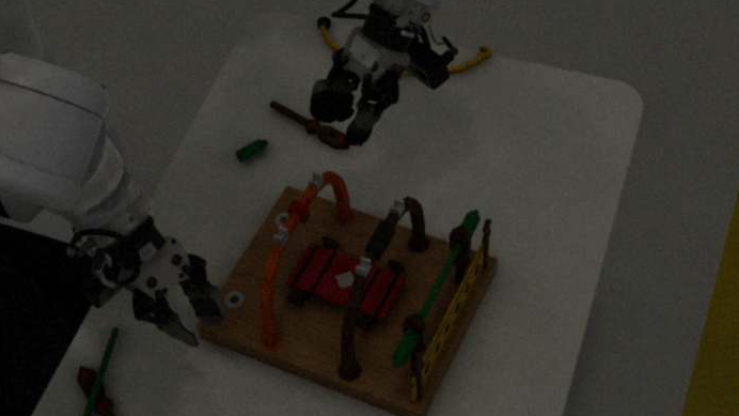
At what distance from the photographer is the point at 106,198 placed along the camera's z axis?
1.357 meters

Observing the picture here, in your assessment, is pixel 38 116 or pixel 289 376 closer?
pixel 38 116

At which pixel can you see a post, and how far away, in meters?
(334, 137), 1.711 meters

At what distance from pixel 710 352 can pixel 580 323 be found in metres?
0.822

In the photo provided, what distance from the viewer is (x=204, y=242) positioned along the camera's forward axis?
1626mm

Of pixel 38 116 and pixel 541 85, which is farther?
pixel 541 85

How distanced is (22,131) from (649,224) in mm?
1652

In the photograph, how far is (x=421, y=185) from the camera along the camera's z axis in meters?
1.666

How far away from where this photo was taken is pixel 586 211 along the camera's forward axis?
5.335 ft

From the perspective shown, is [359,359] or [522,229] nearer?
[359,359]

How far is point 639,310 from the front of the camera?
2.315 m

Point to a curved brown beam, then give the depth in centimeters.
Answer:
[345, 348], 141.7 centimeters

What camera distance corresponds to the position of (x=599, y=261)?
1577 millimetres

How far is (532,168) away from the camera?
1.674 metres

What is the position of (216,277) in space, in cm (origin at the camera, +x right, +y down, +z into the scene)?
(-19.4, 8.8, 159.1)

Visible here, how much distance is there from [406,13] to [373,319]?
0.374m

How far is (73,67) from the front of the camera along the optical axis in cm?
279.9

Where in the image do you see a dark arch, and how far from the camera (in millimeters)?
(381, 236), 1404 millimeters

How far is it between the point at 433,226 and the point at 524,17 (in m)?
1.303

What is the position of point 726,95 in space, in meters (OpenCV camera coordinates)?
(0.759, -0.238, 2.634)

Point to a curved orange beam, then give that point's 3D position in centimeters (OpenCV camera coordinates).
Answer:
(269, 320), at (-11.6, 13.0, 145.2)
